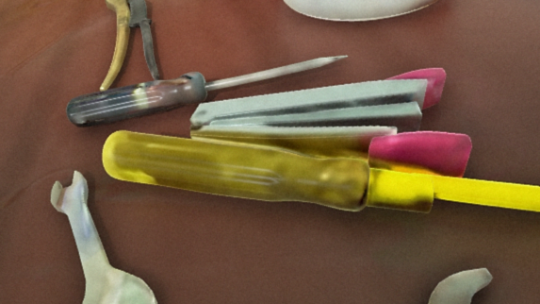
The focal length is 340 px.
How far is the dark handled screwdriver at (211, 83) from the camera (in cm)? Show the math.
Physical size ≈ 13.8 cm
Edge pixels: (67, 114), (345, 55)
Size in pixels = √((345 − 67)² + (114 − 55)²) = 284 px
Depth = focal length × physical size / size in pixels = 340 × 13.8 / 284 = 16.5 cm
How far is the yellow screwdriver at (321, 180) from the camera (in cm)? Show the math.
Physical size ≈ 1.5 cm
Edge pixels: (318, 203), (324, 158)
Size in pixels = √((324 − 318)² + (203 − 158)²) = 45 px
Depth = focal length × physical size / size in pixels = 340 × 1.5 / 45 = 11.3 cm
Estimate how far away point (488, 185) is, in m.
0.099
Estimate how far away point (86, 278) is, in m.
0.110
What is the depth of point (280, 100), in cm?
13.5
